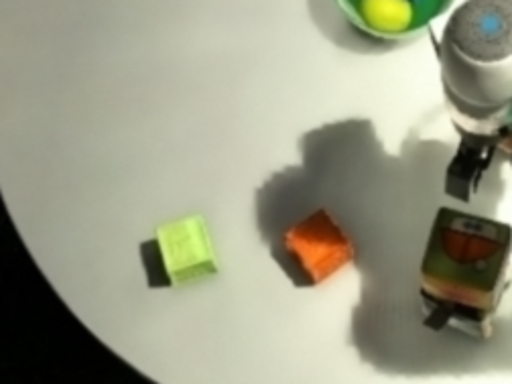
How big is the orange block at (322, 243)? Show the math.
True size ≈ 6.1 cm
Opposite edges: (297, 262), (341, 230)
Apparent size = √((341 − 297)² + (262 − 230)²) = 54 px
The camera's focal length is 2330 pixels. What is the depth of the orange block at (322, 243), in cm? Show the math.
Depth = focal length × true size ÷ apparent size = 2330 × 6.1 ÷ 54 = 263.2 cm
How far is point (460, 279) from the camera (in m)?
2.436
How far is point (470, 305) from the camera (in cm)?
250.2
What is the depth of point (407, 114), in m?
2.679
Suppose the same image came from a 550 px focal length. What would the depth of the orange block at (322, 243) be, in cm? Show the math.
Depth = focal length × true size ÷ apparent size = 550 × 6.1 ÷ 54 = 62.1 cm
